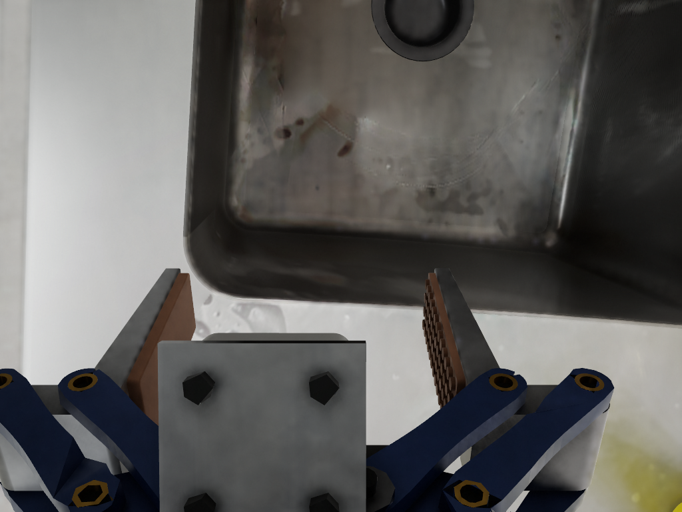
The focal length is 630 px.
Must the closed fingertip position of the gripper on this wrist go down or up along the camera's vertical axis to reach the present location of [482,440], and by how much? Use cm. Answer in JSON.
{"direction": "down", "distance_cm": 3.1}

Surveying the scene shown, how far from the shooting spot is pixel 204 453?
0.08 meters

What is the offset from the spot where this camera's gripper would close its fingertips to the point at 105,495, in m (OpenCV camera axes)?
(-0.030, 0.032, -0.098)

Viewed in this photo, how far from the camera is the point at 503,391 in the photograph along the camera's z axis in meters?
0.13

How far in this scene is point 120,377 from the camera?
0.14 meters

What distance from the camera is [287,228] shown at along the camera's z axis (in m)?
0.67

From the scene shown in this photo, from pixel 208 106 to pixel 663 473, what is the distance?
411 mm

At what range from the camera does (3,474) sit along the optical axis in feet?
0.46

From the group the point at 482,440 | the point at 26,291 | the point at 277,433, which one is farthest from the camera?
the point at 26,291

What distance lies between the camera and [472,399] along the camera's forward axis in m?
0.13

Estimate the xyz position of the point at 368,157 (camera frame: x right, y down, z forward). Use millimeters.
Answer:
(30, -106, 679)

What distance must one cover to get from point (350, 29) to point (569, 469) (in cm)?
59.0

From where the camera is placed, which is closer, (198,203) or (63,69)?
(63,69)

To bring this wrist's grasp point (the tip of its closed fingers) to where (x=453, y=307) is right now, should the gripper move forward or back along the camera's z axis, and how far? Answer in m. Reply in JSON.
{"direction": "back", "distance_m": 0.035}

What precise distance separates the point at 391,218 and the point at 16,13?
1.420 ft

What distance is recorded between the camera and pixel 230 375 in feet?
0.27

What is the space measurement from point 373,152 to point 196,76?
0.34 m

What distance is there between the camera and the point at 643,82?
1.944 feet

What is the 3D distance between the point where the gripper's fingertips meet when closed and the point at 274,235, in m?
0.44

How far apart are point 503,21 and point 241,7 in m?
0.28

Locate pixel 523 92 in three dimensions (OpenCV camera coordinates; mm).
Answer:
(200, -179, 687)

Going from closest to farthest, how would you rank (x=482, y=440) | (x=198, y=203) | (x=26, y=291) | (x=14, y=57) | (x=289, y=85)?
(x=482, y=440) < (x=14, y=57) < (x=26, y=291) < (x=198, y=203) < (x=289, y=85)

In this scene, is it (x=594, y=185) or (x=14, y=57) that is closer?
(x=14, y=57)

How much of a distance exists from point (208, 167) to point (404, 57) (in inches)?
11.69

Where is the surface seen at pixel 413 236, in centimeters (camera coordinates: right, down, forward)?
(8.0, -2.2, 69.3)

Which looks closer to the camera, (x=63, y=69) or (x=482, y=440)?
(x=482, y=440)

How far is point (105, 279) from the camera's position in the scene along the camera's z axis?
372 millimetres
